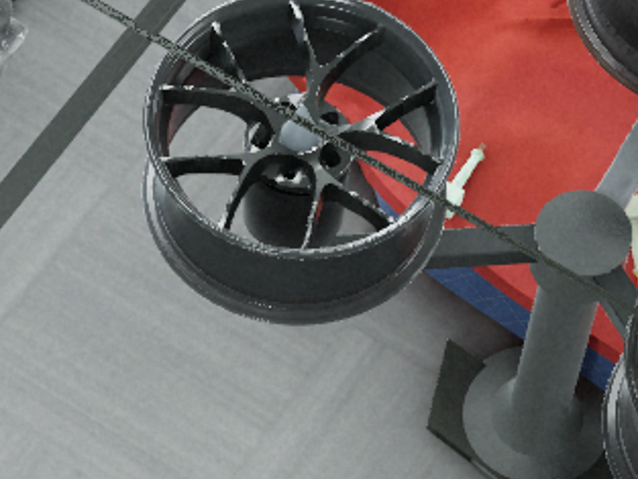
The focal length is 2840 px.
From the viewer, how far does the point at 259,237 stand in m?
4.178

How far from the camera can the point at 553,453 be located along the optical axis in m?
4.878

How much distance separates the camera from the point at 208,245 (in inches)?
158.08

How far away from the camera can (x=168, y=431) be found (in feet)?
16.082

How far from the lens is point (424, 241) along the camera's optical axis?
4.136 m

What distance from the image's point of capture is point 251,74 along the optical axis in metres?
4.247

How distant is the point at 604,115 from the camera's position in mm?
4942

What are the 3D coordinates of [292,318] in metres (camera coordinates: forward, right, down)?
(4.061, -0.038, 0.114)

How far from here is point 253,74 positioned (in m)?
4.249

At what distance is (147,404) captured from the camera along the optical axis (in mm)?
4925
